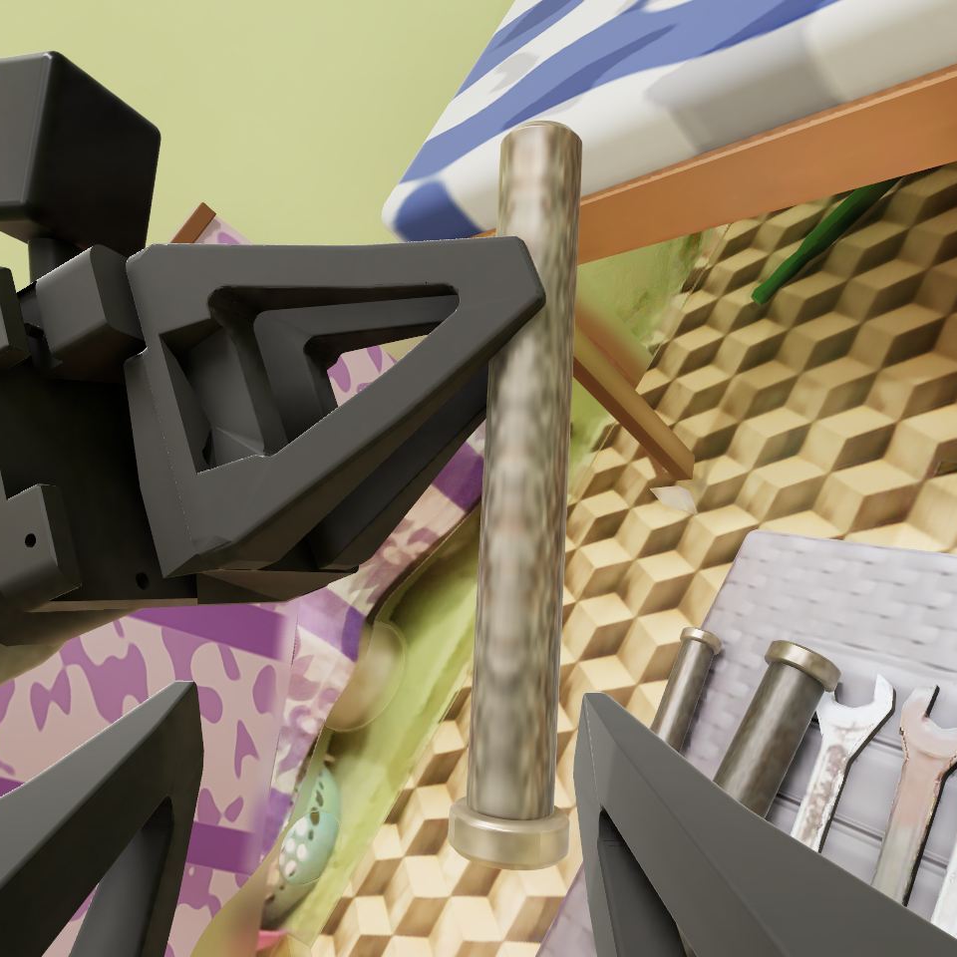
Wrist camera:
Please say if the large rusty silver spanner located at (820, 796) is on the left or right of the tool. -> right
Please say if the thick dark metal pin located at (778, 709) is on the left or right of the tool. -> right
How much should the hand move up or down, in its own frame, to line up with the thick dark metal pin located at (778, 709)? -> down: 22.9 cm
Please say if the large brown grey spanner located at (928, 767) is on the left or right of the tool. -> right
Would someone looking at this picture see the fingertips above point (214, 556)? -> no
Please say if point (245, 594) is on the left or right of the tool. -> left
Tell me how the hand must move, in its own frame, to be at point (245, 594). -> left: 3.7 cm, down: 3.4 cm, forward: 8.4 cm
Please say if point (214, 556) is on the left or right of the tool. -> left
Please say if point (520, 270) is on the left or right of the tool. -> right
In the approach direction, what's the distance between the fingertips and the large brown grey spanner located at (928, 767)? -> approximately 22.7 cm
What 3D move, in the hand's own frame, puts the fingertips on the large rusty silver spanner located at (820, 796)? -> right: 21.3 cm, down: 25.9 cm, forward: 24.2 cm
